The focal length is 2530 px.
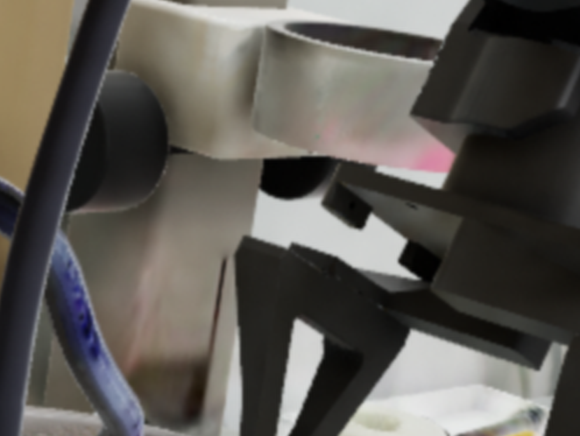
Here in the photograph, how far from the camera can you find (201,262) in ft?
3.092

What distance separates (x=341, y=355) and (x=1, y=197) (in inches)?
16.40

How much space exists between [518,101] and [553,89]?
10mm

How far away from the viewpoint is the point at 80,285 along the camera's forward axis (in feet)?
1.185

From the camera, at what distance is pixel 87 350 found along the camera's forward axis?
36.5cm

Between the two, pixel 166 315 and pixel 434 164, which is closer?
pixel 434 164

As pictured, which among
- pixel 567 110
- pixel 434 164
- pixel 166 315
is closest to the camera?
pixel 567 110

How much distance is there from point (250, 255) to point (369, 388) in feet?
0.203

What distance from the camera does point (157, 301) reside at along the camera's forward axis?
92.9 centimetres

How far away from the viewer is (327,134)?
2.745 ft

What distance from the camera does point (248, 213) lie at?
0.956 m

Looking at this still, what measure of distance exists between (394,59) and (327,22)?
0.082 m

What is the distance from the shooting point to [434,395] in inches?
45.99

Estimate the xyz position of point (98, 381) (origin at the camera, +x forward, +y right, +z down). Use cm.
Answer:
(36.9, -2.8, 2.4)

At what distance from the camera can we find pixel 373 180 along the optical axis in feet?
2.326

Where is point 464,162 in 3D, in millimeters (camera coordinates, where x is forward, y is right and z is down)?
(702, 48, -16)

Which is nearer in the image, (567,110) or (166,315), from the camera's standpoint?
(567,110)

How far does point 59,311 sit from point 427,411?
2.673 feet

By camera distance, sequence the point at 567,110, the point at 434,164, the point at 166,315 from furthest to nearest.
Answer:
the point at 166,315 → the point at 434,164 → the point at 567,110

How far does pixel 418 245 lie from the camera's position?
0.750 m

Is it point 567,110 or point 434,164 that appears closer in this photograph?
point 567,110

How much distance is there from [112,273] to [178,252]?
0.083ft

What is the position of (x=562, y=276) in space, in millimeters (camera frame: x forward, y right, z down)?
(662, 71, 15)
